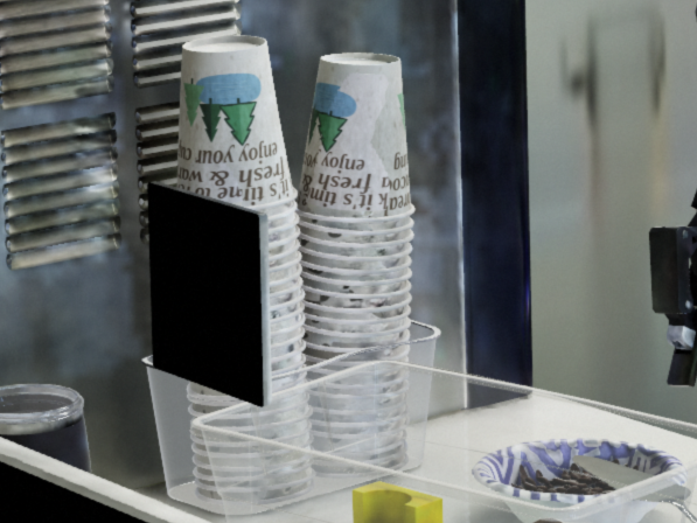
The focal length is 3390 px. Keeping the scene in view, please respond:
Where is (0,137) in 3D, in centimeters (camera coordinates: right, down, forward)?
(-24.5, -8.8, 239.2)

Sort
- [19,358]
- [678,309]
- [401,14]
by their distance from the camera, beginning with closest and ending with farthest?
1. [678,309]
2. [19,358]
3. [401,14]

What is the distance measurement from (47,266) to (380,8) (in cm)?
34.2

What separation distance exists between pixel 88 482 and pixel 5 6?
391 millimetres

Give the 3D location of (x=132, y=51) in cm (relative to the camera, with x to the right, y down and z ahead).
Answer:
(-15.6, -15.1, 244.6)

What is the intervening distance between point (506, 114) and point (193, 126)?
355 mm

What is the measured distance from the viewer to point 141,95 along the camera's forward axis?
2.457 meters

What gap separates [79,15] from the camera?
2.418 metres

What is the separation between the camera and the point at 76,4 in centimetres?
241.3

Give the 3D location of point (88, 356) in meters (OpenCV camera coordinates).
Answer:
(-0.189, 0.069, 2.463)

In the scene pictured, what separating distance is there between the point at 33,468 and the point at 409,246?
42.3 centimetres

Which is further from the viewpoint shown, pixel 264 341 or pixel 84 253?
pixel 84 253

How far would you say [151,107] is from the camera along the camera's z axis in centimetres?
246.8

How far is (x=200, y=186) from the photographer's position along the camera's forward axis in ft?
7.880

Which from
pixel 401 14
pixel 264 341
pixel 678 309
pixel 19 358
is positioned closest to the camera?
pixel 264 341

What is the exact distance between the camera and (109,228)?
8.066 ft

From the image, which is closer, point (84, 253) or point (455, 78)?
point (84, 253)

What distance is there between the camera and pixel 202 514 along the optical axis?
2451 mm

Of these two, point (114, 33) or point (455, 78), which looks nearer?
point (114, 33)

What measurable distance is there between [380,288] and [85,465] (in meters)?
0.287

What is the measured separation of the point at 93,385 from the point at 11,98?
225 mm

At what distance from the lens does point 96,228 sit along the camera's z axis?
8.047ft

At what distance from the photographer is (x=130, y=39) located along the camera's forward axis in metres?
2.443
